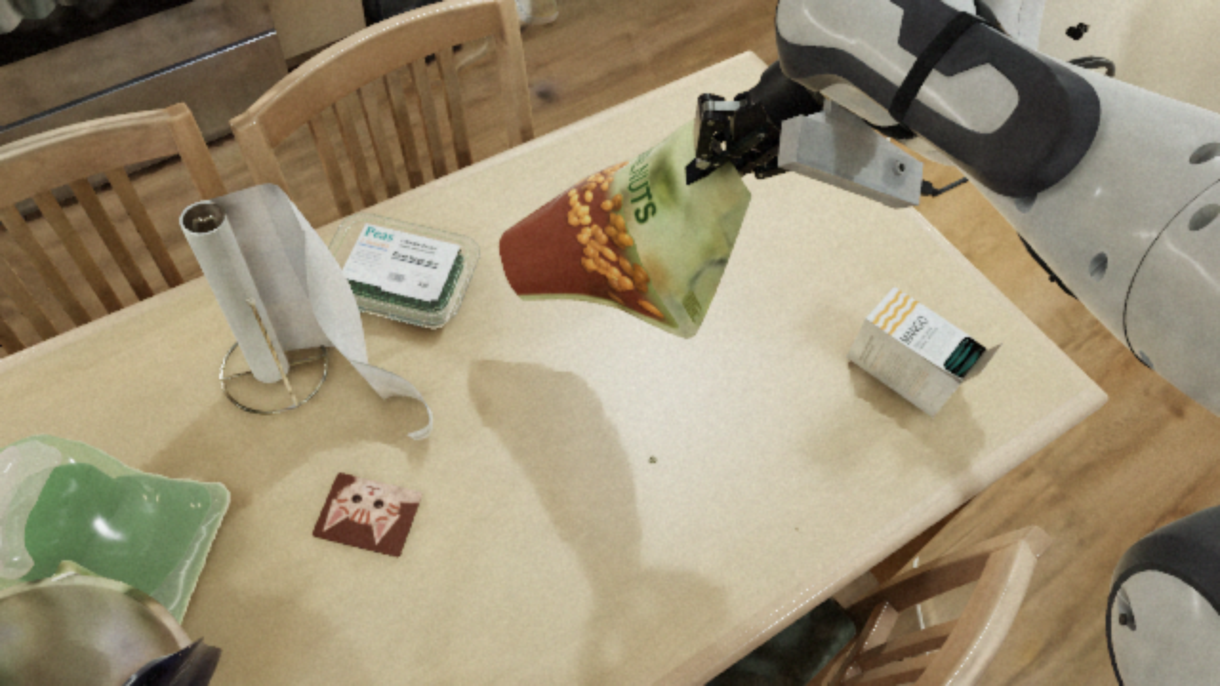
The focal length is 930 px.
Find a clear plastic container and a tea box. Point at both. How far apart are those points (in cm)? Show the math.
Clear plastic container: pixel (387, 260), depth ~ 117.1 cm
Tea box: pixel (900, 361), depth ~ 113.1 cm
Gap in the image plane ~ 64.3 cm
Depth gap = 117.1 - 113.1 = 4.0 cm
Straight-line distance = sqrt(gap in the image plane**2 + depth gap**2) = sqrt(64.3**2 + 4.0**2) = 64.4 cm
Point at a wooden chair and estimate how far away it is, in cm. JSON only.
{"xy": [307, 92], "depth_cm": 126.6}
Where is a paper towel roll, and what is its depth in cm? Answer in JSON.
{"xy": [288, 254], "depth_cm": 100.4}
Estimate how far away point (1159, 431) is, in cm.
205.9
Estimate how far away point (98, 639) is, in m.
0.907
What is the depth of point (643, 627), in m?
0.995
